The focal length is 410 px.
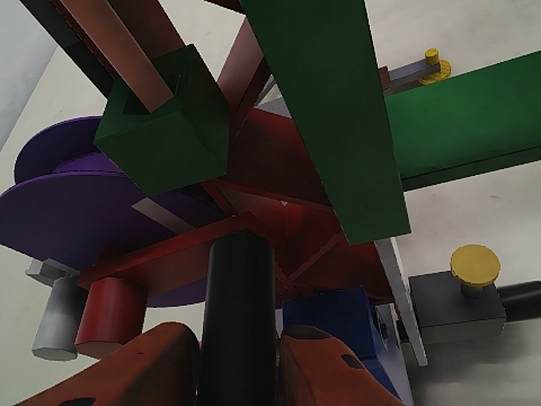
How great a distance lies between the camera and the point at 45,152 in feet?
0.362

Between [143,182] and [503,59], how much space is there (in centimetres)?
31.1

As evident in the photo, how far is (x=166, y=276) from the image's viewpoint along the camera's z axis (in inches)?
4.23

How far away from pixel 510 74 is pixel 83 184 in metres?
0.102

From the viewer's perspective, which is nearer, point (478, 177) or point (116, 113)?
point (116, 113)

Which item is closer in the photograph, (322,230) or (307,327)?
(307,327)

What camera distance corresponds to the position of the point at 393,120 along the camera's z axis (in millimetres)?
100

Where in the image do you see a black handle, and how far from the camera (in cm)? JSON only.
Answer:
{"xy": [222, 358], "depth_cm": 7.4}

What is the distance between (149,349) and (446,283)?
0.153 meters

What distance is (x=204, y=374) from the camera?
0.075m

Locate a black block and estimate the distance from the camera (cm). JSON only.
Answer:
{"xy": [450, 299], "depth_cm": 17.6}

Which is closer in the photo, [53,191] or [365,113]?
[365,113]

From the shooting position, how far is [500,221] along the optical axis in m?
0.227

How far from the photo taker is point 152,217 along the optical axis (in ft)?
0.341

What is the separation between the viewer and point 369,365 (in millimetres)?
123

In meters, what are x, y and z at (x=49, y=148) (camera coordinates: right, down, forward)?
(-0.060, -0.015, 0.109)

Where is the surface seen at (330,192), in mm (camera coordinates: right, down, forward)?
(11, -2, 75)

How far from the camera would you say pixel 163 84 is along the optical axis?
6.0cm

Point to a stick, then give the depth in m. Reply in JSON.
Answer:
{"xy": [142, 71], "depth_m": 0.056}

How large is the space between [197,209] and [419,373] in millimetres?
158
